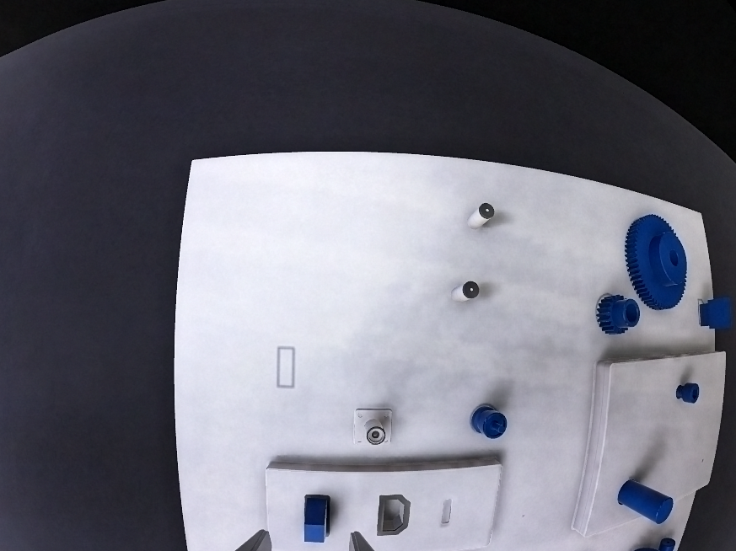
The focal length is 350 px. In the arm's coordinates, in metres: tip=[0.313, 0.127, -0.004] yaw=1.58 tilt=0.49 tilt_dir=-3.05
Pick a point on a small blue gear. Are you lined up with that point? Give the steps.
Small blue gear: at (613, 316)
Spot straight below the gripper: (319, 482)
Offset right in the image ≈ 0.161 m
Offset up in the image ≈ 0.078 m
Image right, in the arm's axes = (cos(yaw), sin(yaw)) = (cos(1.58), sin(1.58)) = (-0.009, 1.000)
Image up, in the arm's axes = (-sin(yaw), cos(yaw)) = (-1.000, -0.009)
Move = offset right * image right + offset up * image up = 0.161 * (-0.009, 1.000) + 0.078 * (-1.000, -0.009) = (-0.079, 0.160) m
Goal = tip + move = (0.313, 0.127) + (-0.079, 0.160) = (0.234, 0.287) m
Length of the move = sqrt((-0.079)^2 + 0.160^2) = 0.178 m
Lined up (within 0.02 m)? 0.178 >= 0.02, so no
